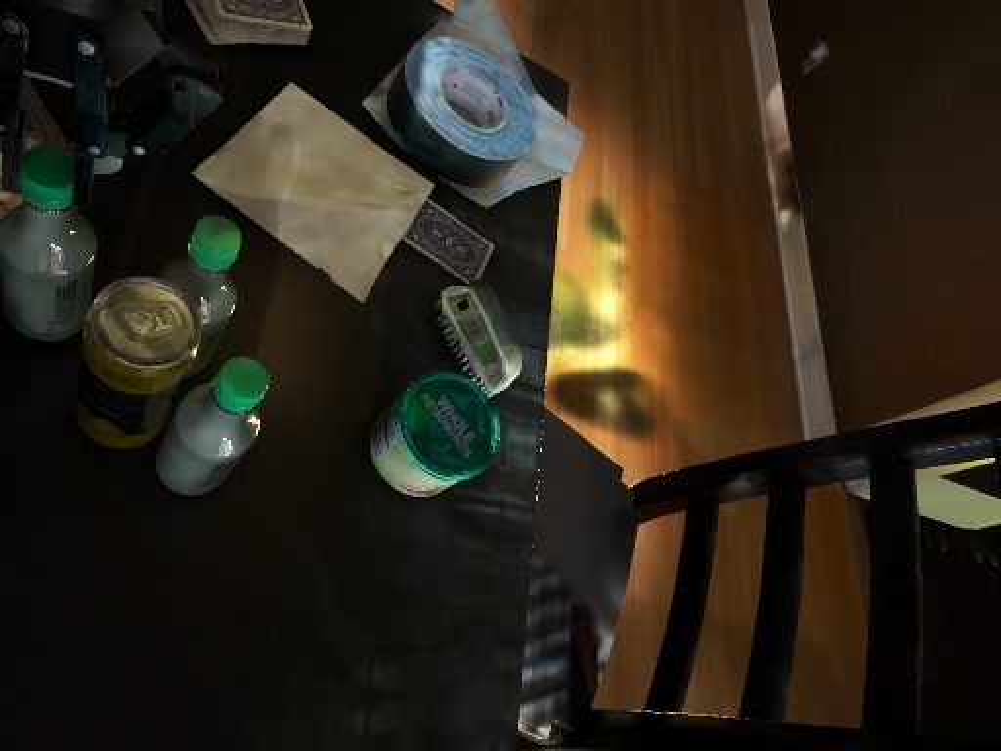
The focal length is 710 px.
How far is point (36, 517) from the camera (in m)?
0.439
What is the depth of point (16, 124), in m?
0.322
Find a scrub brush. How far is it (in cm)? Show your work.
Location: (499, 345)
Endpoints: (454, 285), (506, 388)
Span in the image = sqrt((506 - 454)**2 + (388 - 285)**2) = 115 px
Actual span ~ 10.7 cm
Distance from the camera = focal length * actual span / span in the image = 710 * 10.7 / 115 = 66.1 cm
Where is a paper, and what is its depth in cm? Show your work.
Location: (315, 153)
Endpoints: (243, 127), (396, 242)
Span in the image = sqrt((396 - 243)**2 + (242 - 127)**2) = 191 px
Actual span ~ 16.5 cm
Distance from the camera = focal length * actual span / span in the image = 710 * 16.5 / 191 = 61.3 cm
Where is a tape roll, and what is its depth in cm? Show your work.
Location: (458, 145)
Endpoints: (403, 62), (516, 162)
Span in the image = sqrt((516 - 403)**2 + (162 - 62)**2) = 151 px
Actual span ~ 14.6 cm
Distance from the camera = focal length * actual span / span in the image = 710 * 14.6 / 151 = 68.6 cm
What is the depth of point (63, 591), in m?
0.432
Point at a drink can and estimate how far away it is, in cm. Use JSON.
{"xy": [131, 345], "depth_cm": 37.0}
